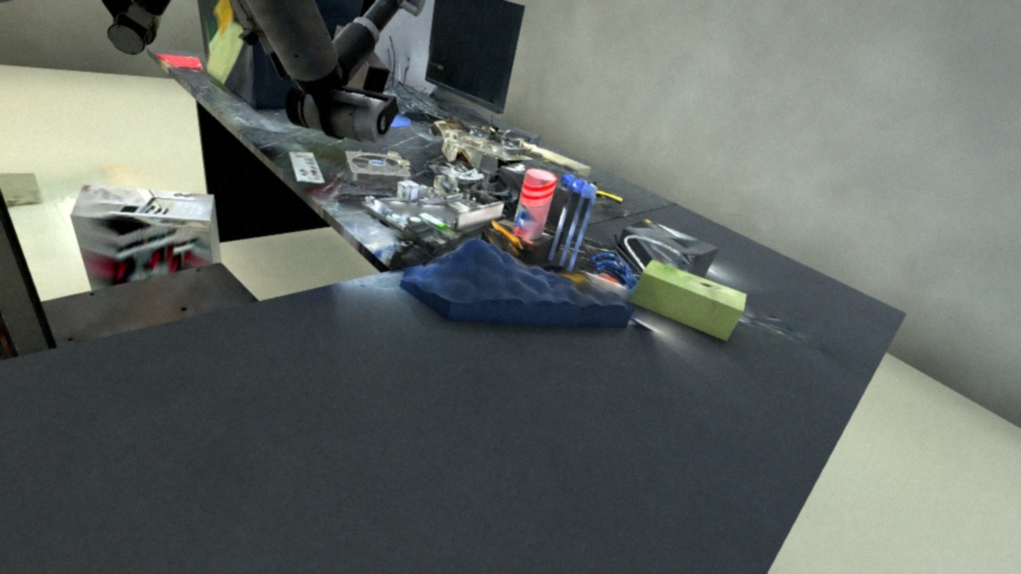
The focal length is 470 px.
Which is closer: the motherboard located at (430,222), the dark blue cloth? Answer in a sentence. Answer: For the motherboard located at (430,222) versus the dark blue cloth, closer to the camera is the dark blue cloth.
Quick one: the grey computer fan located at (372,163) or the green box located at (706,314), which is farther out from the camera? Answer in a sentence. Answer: Between the green box located at (706,314) and the grey computer fan located at (372,163), the greater distance from the camera belongs to the grey computer fan.
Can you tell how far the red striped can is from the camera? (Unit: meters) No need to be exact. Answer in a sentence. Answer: The camera sees the red striped can at a depth of 0.77 metres.
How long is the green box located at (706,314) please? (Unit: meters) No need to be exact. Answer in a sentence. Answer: End to end, the green box located at (706,314) spans about 0.16 metres.
